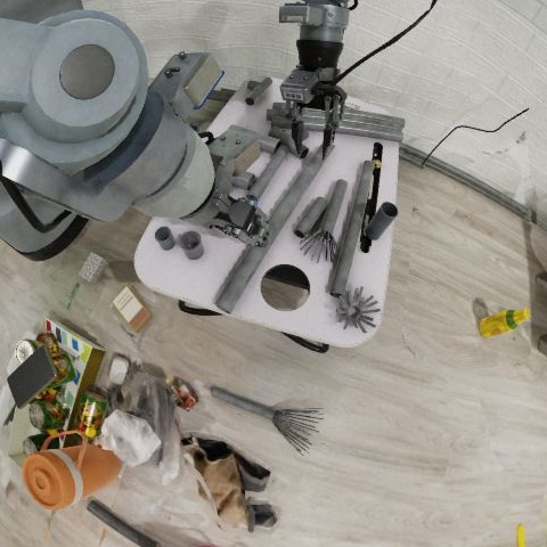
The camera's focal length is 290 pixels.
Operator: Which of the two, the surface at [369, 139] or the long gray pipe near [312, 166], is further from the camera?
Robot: surface at [369, 139]
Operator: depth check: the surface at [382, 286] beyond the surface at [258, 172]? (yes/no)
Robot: No
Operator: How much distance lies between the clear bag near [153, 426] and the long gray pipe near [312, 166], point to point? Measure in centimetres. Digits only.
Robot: 55.2
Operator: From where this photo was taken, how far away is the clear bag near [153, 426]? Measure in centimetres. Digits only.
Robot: 44.7
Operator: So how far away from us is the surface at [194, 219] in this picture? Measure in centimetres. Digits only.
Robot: 24.7
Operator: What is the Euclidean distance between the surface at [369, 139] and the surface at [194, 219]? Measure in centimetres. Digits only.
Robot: 48.3
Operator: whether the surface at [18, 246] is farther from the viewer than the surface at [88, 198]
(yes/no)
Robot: Yes
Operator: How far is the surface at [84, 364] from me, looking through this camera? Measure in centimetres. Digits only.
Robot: 52.1
